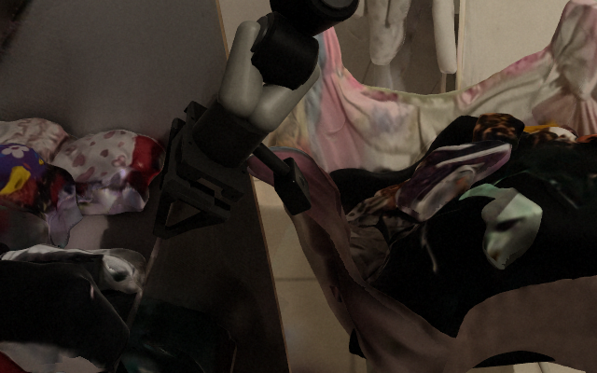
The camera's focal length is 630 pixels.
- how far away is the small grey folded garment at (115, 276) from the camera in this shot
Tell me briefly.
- Close to 0.64 m.
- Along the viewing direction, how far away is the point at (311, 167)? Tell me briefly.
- 0.83 m or so.
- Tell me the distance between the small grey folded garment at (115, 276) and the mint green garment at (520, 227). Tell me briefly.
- Around 0.55 m.
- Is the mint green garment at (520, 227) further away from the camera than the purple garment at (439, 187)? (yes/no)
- No.
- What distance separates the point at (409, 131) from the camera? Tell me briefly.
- The point at (409, 131) sits about 1.33 m away.
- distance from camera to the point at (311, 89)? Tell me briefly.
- Close to 1.23 m.
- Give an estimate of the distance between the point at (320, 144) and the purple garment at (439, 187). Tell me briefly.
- About 0.34 m.
